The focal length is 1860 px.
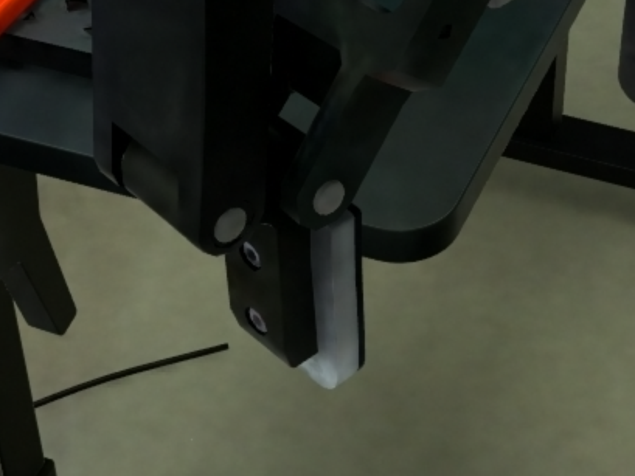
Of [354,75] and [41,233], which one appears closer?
[354,75]

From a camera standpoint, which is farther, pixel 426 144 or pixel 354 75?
pixel 426 144

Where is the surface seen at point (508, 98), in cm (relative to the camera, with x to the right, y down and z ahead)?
(6.7, -4.9, 64.8)

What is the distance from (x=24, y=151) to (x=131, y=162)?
15.41 inches

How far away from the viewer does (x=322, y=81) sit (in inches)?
10.75

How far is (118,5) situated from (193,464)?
1563 mm

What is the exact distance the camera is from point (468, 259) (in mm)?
1984

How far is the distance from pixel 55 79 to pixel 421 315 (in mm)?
1281

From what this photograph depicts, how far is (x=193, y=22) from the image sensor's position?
0.23 meters

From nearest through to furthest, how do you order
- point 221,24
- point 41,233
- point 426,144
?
1. point 221,24
2. point 426,144
3. point 41,233

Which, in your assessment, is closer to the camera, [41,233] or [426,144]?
[426,144]

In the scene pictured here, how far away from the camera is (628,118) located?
214.8 cm

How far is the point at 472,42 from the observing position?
26.49 inches

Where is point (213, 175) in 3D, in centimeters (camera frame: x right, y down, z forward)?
(-1.4, -0.8, 24.9)

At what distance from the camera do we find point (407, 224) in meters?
0.60

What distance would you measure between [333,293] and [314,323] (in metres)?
0.01

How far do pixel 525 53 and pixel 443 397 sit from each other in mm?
1195

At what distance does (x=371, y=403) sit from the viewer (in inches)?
72.30

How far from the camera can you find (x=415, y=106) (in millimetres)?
647

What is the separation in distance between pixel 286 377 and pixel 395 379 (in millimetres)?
109

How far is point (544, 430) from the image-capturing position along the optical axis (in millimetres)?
1804

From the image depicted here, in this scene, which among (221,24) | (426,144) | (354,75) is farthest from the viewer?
(426,144)

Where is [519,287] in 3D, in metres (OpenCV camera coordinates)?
(0.211, 0.052, 1.950)
